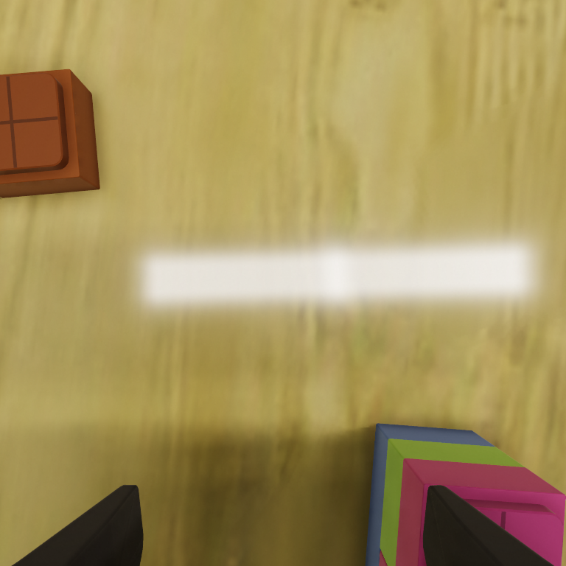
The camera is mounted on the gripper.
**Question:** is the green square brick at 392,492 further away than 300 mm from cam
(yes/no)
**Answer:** No.

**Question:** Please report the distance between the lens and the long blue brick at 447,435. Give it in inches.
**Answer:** 6.7 in.

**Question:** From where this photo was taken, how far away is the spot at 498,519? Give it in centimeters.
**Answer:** Estimated at 11.8 cm.

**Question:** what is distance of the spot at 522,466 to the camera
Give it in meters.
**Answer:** Estimated at 0.142 m.

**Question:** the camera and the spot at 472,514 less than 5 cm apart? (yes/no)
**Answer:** No.

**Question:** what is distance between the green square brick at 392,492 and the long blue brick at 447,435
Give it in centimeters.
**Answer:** Roughly 3.1 cm.

